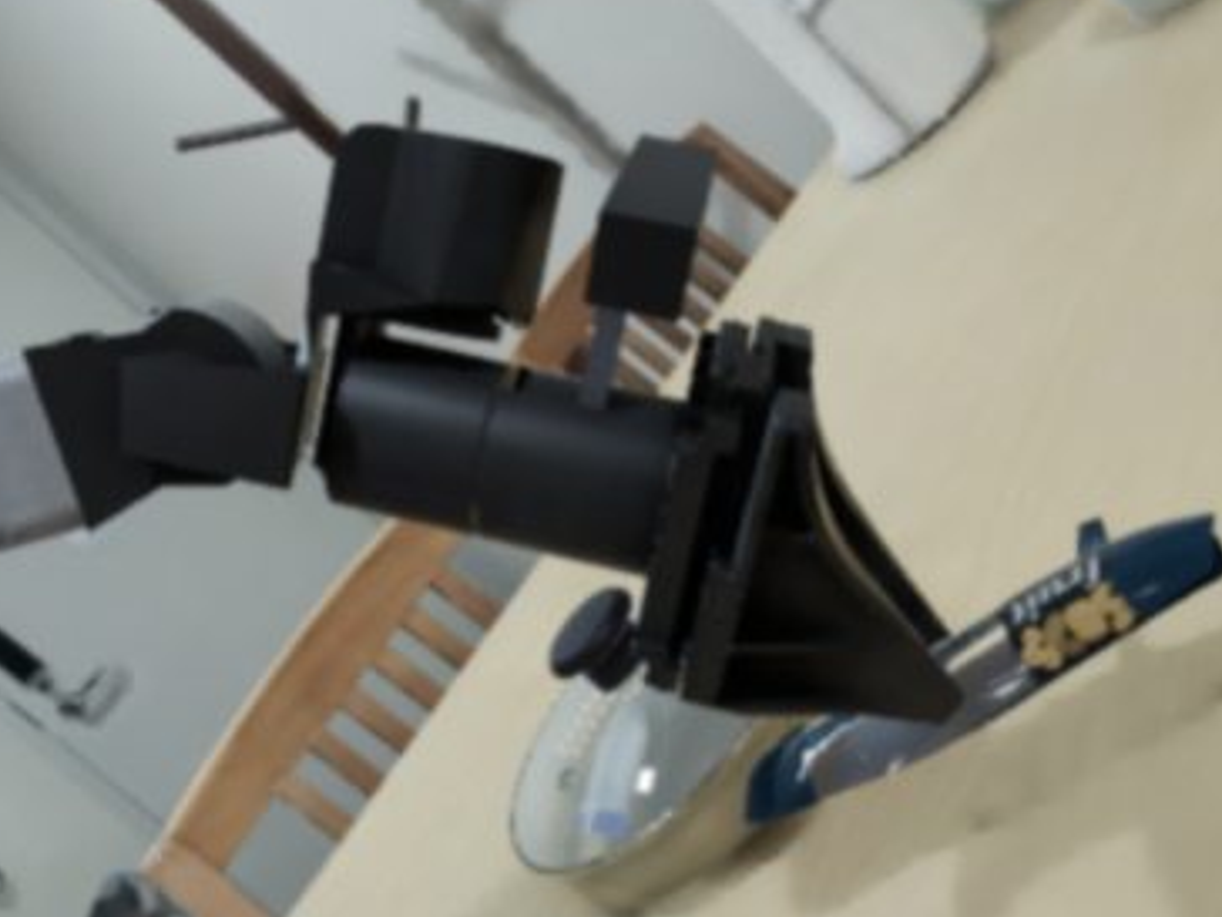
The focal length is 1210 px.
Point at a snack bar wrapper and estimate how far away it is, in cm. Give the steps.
Pixel: (988, 653)
Opposite edges: (745, 804), (1215, 510)
Apparent span = √((1215 - 745)² + (804 - 510)²) = 554 px
Physical span ≈ 17.2 cm
Depth = focal length × physical span / apparent span = 1210 × 17.2 / 554 = 37.6 cm
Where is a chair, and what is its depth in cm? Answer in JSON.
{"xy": [203, 814], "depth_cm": 96.1}
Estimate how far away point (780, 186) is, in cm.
150.7
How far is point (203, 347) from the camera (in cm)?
35.3
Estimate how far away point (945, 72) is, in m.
1.02
